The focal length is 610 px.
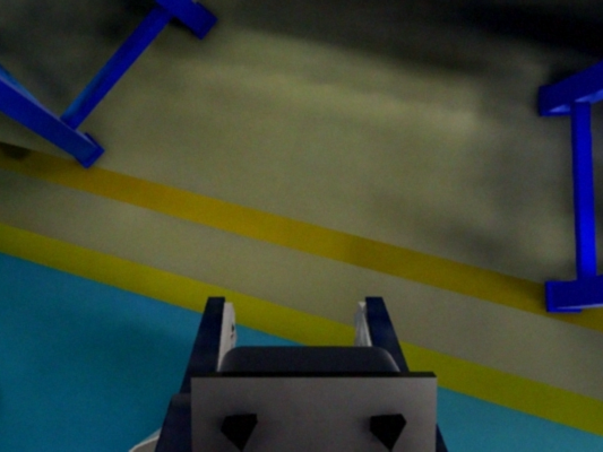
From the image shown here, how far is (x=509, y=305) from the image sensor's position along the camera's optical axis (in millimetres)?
1066

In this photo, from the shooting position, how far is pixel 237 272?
1.144m

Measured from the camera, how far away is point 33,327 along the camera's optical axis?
1201mm

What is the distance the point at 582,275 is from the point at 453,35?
47.5 cm

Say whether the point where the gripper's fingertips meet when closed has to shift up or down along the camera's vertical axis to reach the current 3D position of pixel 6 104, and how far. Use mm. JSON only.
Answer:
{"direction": "up", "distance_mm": 214}

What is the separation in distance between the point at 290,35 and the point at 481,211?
480 mm

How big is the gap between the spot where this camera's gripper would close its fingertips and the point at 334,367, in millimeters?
89

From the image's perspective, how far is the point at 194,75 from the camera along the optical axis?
118.0 centimetres

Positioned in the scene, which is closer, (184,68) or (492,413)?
(492,413)

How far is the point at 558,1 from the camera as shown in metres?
1.086

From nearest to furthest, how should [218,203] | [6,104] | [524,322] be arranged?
[6,104], [524,322], [218,203]

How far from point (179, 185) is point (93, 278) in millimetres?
249

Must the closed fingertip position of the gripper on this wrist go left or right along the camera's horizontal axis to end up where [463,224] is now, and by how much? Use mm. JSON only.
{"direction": "right", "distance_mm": 286}

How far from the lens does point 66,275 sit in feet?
3.927

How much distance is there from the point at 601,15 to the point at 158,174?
0.843m

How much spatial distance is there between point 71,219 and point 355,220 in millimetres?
560

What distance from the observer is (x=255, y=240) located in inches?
44.96

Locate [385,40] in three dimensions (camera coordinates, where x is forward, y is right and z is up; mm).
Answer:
(1128, 153, 341)

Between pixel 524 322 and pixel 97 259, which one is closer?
pixel 524 322

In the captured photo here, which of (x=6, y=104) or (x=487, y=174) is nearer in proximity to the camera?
(x=6, y=104)

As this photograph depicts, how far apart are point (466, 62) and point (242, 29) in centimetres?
42.1

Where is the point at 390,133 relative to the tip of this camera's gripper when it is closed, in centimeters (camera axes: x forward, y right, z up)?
(95.3, 16.4, 19.3)

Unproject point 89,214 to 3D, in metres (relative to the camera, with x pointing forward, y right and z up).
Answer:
(1.196, -0.418, 0.023)

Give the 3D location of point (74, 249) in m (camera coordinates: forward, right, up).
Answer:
(1.195, -0.449, -0.046)

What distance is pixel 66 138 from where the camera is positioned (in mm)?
1095

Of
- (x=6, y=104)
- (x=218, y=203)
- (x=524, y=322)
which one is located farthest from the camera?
(x=218, y=203)

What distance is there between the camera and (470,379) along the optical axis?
1.068 m
